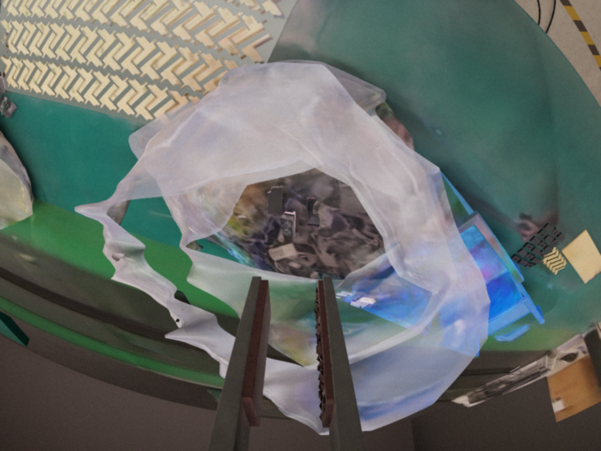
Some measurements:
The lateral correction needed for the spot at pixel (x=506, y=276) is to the right.
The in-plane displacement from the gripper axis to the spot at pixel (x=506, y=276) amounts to 25 centimetres to the right and 11 centimetres down.
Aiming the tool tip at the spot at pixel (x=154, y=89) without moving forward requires 10 centimetres to the left and 9 centimetres up.
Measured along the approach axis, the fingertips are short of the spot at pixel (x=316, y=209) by 8 centimetres.
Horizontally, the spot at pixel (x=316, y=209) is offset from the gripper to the right.
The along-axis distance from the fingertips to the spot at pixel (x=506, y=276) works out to 14 centimetres.
